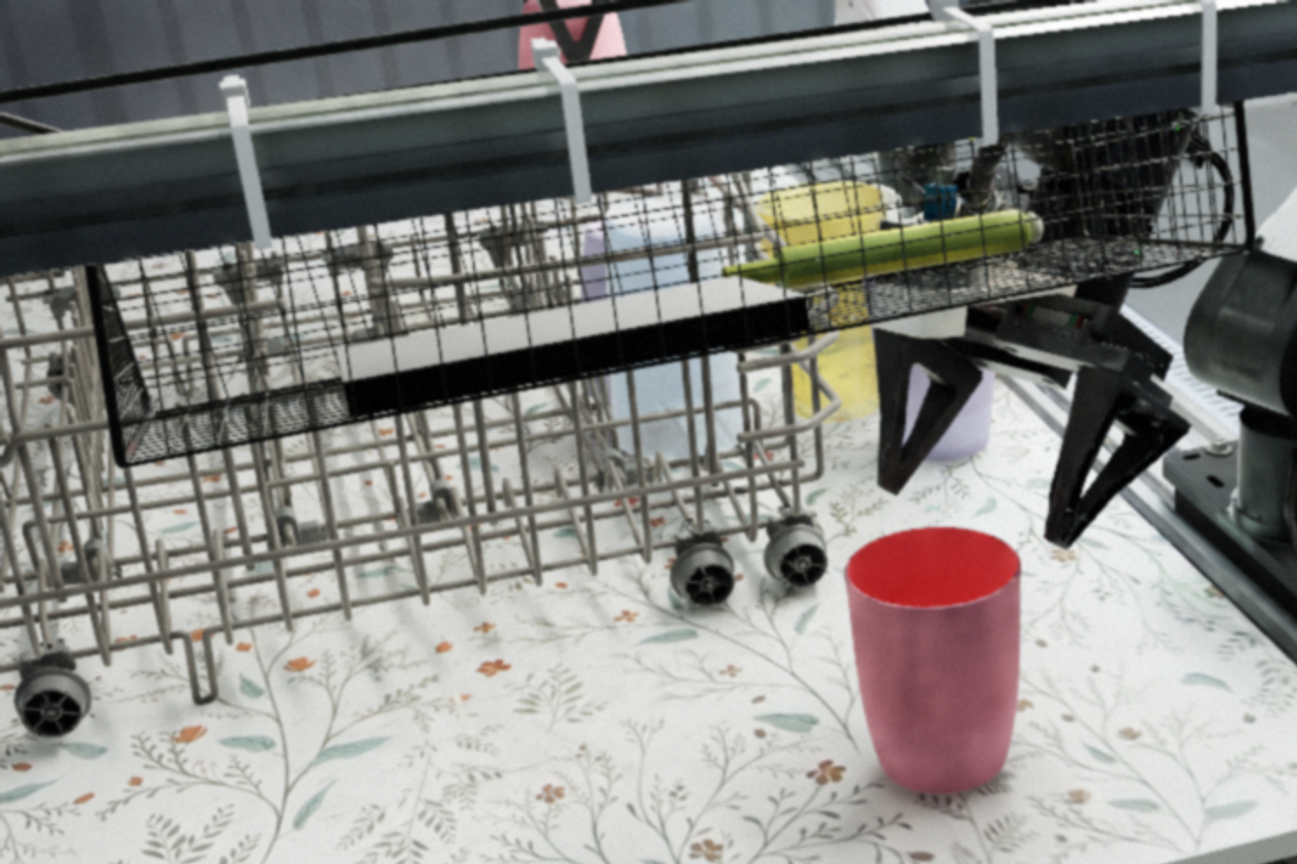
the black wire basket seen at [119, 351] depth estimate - 64.0 cm
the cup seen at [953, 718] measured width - 7.2 cm
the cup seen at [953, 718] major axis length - 12.1 cm
